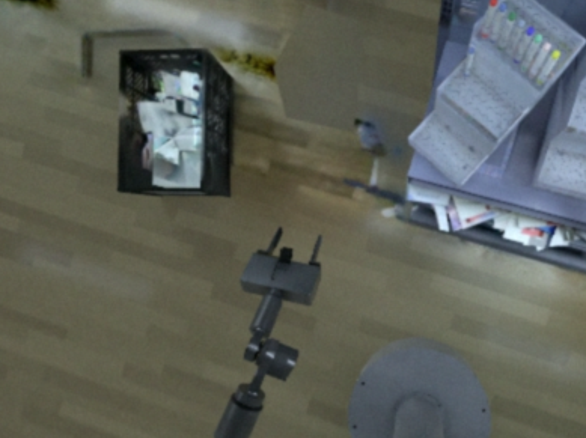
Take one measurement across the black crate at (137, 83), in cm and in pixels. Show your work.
Actual size ≈ 55.3 cm
Edges: (174, 195), (176, 48)
Apparent size = √((176 − 174)² + (195 − 48)²) = 147 px
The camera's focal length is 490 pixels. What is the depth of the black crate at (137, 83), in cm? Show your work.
Distance from the camera = focal length × actual size / apparent size = 490 × 55.3 / 147 = 184.3 cm
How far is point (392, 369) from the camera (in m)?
1.759
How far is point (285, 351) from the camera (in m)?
1.004
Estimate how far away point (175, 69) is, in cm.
200.3
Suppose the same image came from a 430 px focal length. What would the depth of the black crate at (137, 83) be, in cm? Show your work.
Distance from the camera = focal length × actual size / apparent size = 430 × 55.3 / 147 = 161.8 cm
